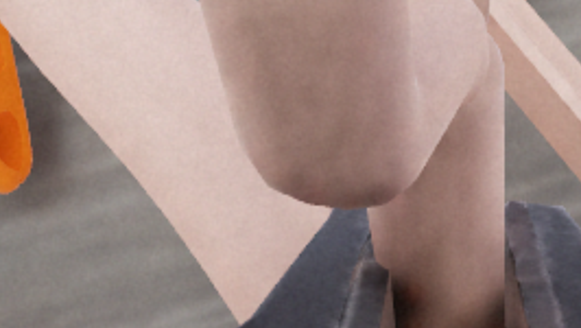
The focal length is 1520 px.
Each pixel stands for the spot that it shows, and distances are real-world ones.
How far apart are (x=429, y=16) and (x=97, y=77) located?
114 mm

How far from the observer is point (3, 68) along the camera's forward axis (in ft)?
0.984

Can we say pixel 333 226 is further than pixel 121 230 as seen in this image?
No

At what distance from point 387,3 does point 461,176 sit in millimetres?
43

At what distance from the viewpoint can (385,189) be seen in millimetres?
73

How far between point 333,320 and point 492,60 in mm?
22

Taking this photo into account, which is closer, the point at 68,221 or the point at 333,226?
the point at 333,226

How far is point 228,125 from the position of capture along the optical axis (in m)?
0.176

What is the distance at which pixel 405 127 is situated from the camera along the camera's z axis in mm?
70

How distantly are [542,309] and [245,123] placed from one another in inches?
1.95

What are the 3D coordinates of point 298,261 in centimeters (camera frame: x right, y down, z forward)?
(0.1, 0.8, 12.4)

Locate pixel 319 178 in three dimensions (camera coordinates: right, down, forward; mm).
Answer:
(1, 1, 71)

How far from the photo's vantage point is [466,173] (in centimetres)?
10.4

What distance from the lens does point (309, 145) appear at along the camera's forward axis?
68 millimetres

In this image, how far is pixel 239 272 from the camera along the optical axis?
6.47 inches

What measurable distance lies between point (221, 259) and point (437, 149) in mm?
71

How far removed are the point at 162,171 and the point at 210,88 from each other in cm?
1.2

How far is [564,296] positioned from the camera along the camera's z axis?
0.376 feet

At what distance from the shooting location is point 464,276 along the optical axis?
0.116 m

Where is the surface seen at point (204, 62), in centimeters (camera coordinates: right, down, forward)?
(-1.0, -1.2, 18.7)
